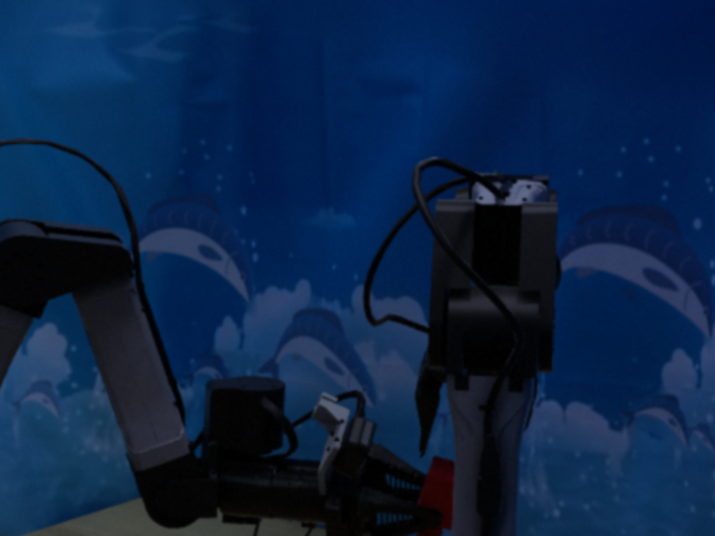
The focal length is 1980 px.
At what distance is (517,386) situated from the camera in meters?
1.431

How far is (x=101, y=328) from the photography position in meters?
1.760

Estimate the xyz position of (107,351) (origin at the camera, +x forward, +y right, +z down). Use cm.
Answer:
(176.7, -22.1, 7.4)

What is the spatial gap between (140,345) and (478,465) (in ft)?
1.464

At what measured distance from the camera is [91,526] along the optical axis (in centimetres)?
218.5

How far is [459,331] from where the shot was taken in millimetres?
1434

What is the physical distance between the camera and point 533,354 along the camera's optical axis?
142.7 centimetres

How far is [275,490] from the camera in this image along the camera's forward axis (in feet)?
5.946

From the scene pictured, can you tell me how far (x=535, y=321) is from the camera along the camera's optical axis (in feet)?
4.687

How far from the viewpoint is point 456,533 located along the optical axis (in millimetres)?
1436

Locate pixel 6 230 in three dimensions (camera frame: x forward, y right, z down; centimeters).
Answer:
(174.7, -30.5, -3.2)

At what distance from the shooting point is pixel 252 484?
181.8cm

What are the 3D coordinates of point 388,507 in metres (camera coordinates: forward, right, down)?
(1.784, 0.028, 0.216)
